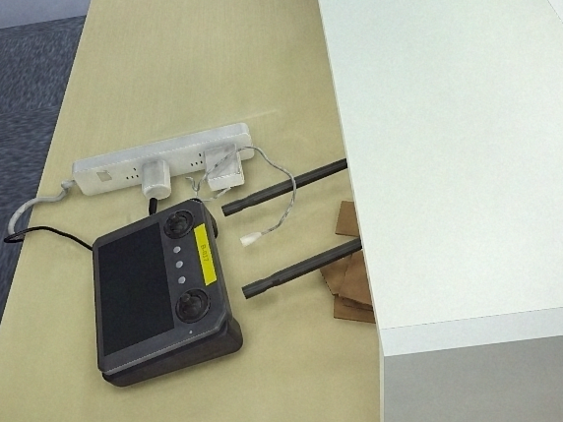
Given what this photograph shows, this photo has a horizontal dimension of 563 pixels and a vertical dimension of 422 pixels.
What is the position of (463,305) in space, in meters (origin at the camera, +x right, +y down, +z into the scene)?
(0.099, 0.052, 0.304)

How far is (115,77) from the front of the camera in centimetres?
90.0

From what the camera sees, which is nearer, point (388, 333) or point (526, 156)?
point (388, 333)

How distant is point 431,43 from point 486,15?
58mm

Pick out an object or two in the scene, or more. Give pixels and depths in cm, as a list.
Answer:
- power cord [68,184]: 71.9 cm
- brown flat sheet [340,310]: 58.6 cm
- black electronic gadget [162,264]: 59.8 cm
- white power strip [161,164]: 71.0 cm
- black cord [35,228]: 71.7 cm

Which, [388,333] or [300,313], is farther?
[300,313]

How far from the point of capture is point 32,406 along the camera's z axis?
573mm

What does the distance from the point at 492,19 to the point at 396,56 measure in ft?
0.292

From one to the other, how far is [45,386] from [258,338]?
0.228 m

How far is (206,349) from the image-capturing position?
0.548 metres

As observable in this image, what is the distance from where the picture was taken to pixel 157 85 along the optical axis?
0.872 m

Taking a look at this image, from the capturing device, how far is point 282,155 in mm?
739

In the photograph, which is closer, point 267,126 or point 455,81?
point 455,81

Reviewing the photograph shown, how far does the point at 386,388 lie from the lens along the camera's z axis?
32.9 centimetres

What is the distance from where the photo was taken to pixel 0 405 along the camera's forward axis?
579 mm

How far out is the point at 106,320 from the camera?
57.9 centimetres

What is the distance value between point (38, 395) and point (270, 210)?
324 mm

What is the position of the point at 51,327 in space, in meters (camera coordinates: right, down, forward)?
(-0.258, 0.131, 0.628)
